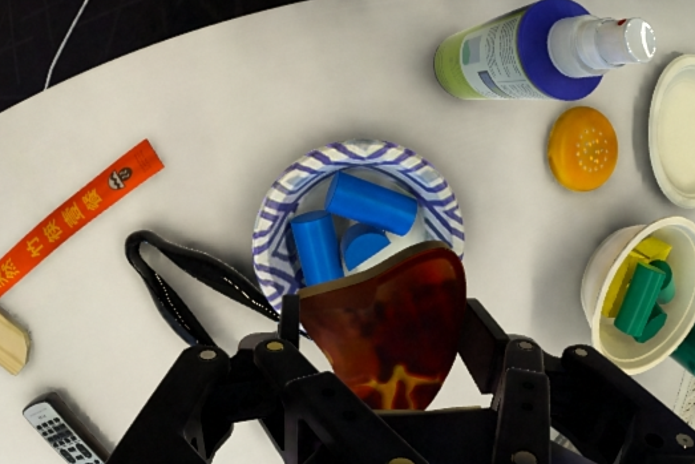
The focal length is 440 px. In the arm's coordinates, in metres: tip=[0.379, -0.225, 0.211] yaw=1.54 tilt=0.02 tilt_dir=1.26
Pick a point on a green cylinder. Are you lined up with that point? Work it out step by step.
Green cylinder: at (635, 301)
Where the gripper would land: (341, 215)
Offset right in the picture ≈ 0.250 m
Offset up in the picture ≈ -0.045 m
Picture right, in the arm's axes = (cos(yaw), sin(yaw)) = (cos(1.54), sin(1.54)) = (0.031, 1.000)
Picture up, in the arm's axes = (-sin(yaw), cos(yaw)) = (-1.000, 0.031)
Move = offset right × picture right + offset up × picture up = 0.250 × (0.031, 1.000) + (-0.045) × (-1.000, 0.031) = (0.053, 0.249) m
Goal = tip + move = (0.379, -0.225) + (0.053, 0.249) = (0.432, 0.024) m
Length of the move = √(0.053² + 0.249²) = 0.255 m
Lined up (within 0.02 m)? 0.255 ≥ 0.02, so no
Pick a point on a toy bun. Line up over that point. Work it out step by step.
Toy bun: at (589, 137)
Where the gripper would land: (341, 215)
Offset right in the picture ≈ 0.194 m
Offset up in the picture ≈ 0.080 m
Picture right, in the arm's axes = (cos(yaw), sin(yaw)) = (cos(1.54), sin(1.54)) = (0.031, 1.000)
Picture up, in the arm's axes = (-sin(yaw), cos(yaw)) = (-1.000, 0.031)
Move = offset right × picture right + offset up × picture up = 0.194 × (0.031, 1.000) + 0.080 × (-1.000, 0.031) = (-0.074, 0.196) m
Goal = tip + move = (0.379, -0.225) + (-0.074, 0.196) = (0.305, -0.029) m
Length of the move = √((-0.074)² + 0.196²) = 0.210 m
Lined up before the move (within 0.02 m)? 0.210 ≥ 0.02, so no
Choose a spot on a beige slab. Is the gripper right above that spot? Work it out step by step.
Beige slab: at (9, 335)
Where the gripper would land: (341, 215)
Offset right in the picture ≈ -0.306 m
Offset up in the picture ≈ -0.119 m
Picture right, in the arm's axes = (cos(yaw), sin(yaw)) = (cos(1.54), sin(1.54)) = (0.031, 1.000)
Picture up, in the arm's axes = (-sin(yaw), cos(yaw)) = (-1.000, 0.031)
Move = offset right × picture right + offset up × picture up = -0.306 × (0.031, 1.000) + (-0.119) × (-1.000, 0.031) = (0.110, -0.310) m
Goal = tip + move = (0.379, -0.225) + (0.110, -0.310) = (0.489, -0.535) m
Length of the move = √(0.110² + (-0.310)²) = 0.329 m
Lined up (within 0.02 m)? 0.329 ≥ 0.02, so no
